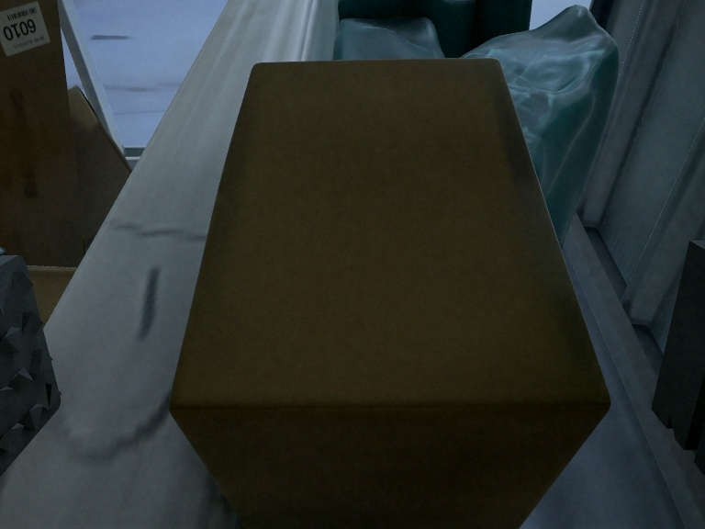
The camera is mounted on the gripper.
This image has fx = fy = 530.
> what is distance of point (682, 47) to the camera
Roughly 55.2 centimeters
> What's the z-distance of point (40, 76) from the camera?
Roughly 56.9 centimeters
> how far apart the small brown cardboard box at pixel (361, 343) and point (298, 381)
Roughly 1.0 centimeters
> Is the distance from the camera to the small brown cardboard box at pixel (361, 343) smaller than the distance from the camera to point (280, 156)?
Yes
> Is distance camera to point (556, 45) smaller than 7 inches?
No
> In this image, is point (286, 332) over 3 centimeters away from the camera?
Yes
